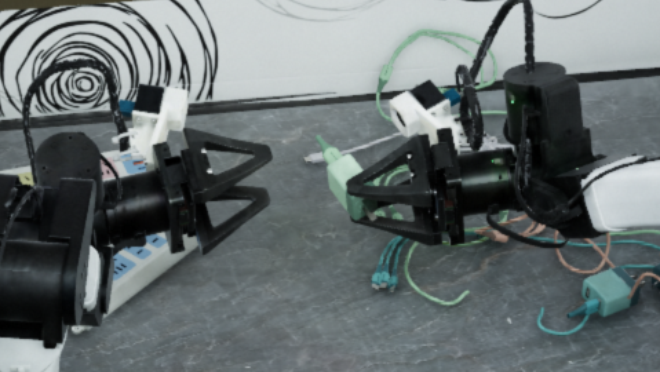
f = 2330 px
the spot at x=130, y=331 depth - 2.32 meters
farther object (the green cable near x=389, y=68 | the green plug near x=342, y=168) - the green cable
lens-to-teal plug near x=606, y=285 distance - 2.37 meters
the spot at x=358, y=137 camera distance - 2.58 meters
farther one between the spot at x=361, y=188 and the spot at x=491, y=262 - the spot at x=491, y=262
closest to lens, the spot at x=102, y=240 or the spot at x=557, y=281 - the spot at x=102, y=240
